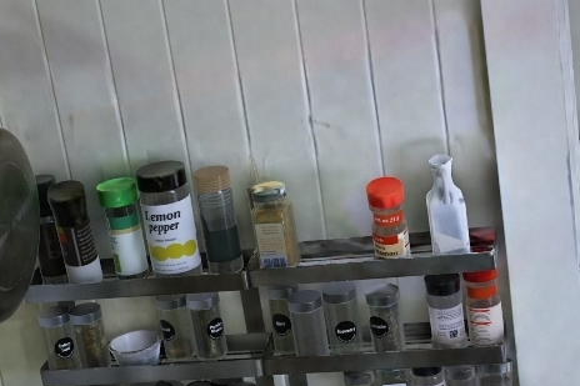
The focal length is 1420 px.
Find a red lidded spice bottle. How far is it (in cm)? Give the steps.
Pixel: (391, 235)
Edges: (372, 233), (407, 228)
Apparent span = sqrt((407 - 372)^2 + (233 - 228)^2) = 35 px
Actual span ≈ 4.3 cm
Distance = focal length * actual span / apparent span = 1420 * 4.3 / 35 = 174.5 cm
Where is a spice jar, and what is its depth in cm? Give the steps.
Pixel: (308, 302)
Edges: (303, 289), (312, 355)
Apparent span = sqrt((312 - 303)^2 + (355 - 289)^2) = 67 px
Actual span ≈ 8.6 cm
Distance = focal length * actual span / apparent span = 1420 * 8.6 / 67 = 182.3 cm
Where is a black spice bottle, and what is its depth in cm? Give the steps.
Pixel: (86, 252)
Edges: (62, 255), (96, 247)
Apparent span = sqrt((96 - 62)^2 + (255 - 247)^2) = 35 px
Actual span ≈ 4.5 cm
Distance = focal length * actual span / apparent span = 1420 * 4.5 / 35 = 182.6 cm
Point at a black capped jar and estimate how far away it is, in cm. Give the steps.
Pixel: (450, 311)
Edges: (430, 321), (463, 317)
Apparent span = sqrt((463 - 430)^2 + (321 - 317)^2) = 33 px
Actual span ≈ 4.2 cm
Distance = focal length * actual span / apparent span = 1420 * 4.2 / 33 = 180.7 cm
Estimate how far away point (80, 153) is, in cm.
189.6
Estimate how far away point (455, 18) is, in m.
1.72
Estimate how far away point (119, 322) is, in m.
1.98
